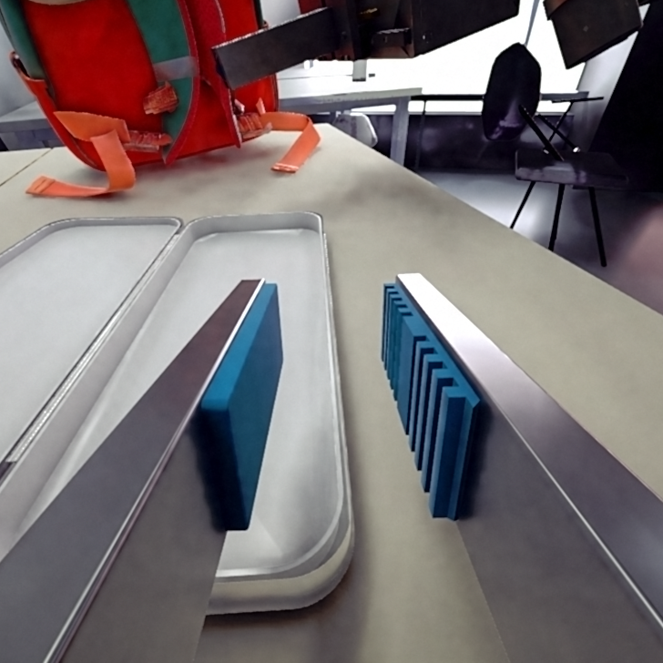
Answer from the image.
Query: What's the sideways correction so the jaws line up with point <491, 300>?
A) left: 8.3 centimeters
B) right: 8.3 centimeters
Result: B
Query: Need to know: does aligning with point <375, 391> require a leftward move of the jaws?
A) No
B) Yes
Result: A
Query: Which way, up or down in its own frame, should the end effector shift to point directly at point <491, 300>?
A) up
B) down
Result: B
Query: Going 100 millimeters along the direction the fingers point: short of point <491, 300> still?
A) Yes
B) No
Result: B
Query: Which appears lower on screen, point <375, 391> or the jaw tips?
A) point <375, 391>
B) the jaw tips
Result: A
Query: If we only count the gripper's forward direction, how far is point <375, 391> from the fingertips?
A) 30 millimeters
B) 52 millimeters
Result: A
